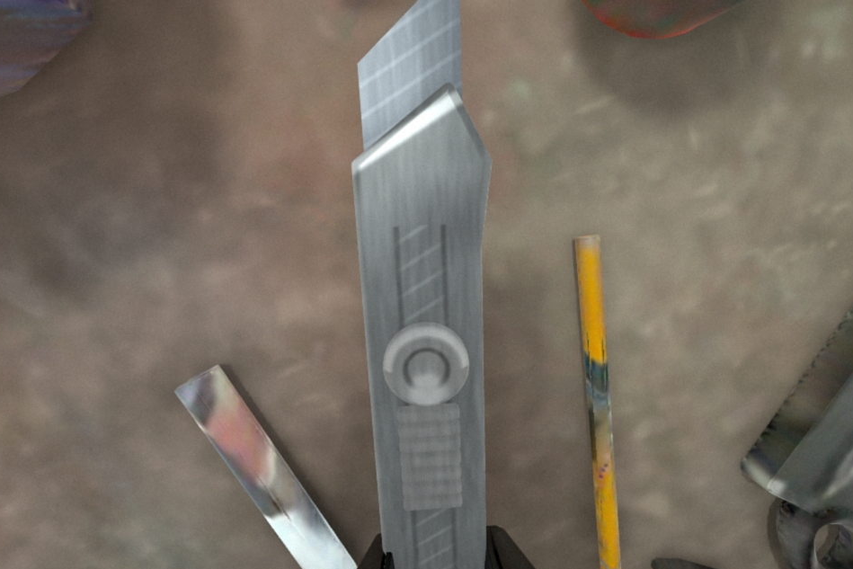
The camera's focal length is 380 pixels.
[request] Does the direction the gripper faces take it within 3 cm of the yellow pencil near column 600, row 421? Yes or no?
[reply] No
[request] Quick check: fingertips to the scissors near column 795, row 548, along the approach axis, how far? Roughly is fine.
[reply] Still 4 cm.
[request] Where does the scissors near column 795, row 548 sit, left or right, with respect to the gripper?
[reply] Right.
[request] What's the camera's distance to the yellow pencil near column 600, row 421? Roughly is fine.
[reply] 13 cm, roughly.
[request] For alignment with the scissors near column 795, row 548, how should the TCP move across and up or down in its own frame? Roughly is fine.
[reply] It's 14 cm right and 5 cm down.
